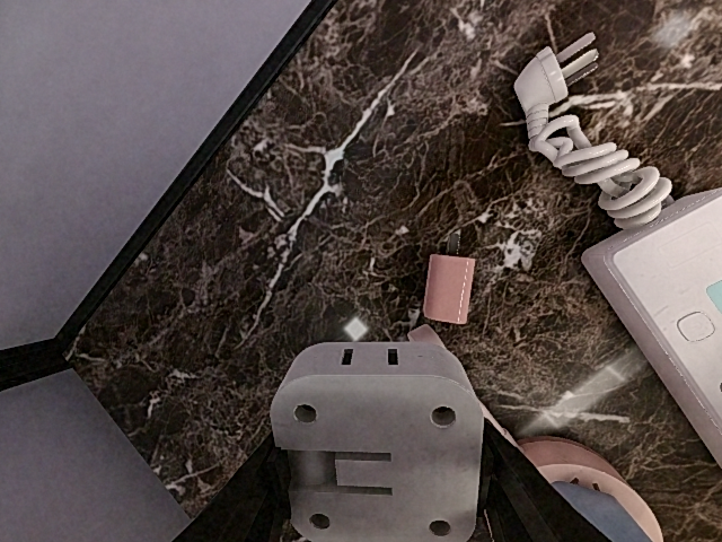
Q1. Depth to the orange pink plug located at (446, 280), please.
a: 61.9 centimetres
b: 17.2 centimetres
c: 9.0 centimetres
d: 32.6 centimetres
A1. b

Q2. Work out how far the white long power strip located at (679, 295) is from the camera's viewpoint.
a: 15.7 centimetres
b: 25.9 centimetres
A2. a

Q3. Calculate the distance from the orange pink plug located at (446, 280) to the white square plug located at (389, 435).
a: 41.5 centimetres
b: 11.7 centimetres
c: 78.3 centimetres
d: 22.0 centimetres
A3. b

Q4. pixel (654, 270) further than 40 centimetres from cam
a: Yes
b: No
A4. b

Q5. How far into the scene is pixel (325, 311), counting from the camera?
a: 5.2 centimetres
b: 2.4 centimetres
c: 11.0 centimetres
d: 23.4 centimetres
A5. d

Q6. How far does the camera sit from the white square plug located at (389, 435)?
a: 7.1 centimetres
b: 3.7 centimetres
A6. a

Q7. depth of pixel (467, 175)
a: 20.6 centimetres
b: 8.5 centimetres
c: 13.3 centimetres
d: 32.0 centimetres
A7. a

